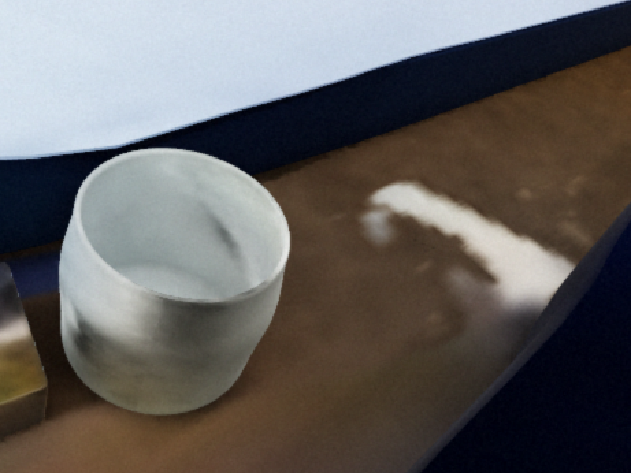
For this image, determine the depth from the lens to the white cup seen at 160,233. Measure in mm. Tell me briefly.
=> It's about 273 millimetres away.
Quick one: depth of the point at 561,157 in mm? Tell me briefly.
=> Around 476 millimetres.
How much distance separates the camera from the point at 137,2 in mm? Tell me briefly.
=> It's roughly 324 millimetres from the lens.
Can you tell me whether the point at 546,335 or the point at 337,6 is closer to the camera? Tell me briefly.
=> the point at 546,335
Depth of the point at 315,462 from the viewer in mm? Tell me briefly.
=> Around 252 millimetres.
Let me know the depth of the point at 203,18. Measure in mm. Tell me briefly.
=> That's 333 millimetres.
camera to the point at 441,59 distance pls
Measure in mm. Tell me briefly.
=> It's roughly 405 millimetres from the lens.
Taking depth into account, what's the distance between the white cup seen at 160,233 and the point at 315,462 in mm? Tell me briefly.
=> About 107 millimetres, straight-line.
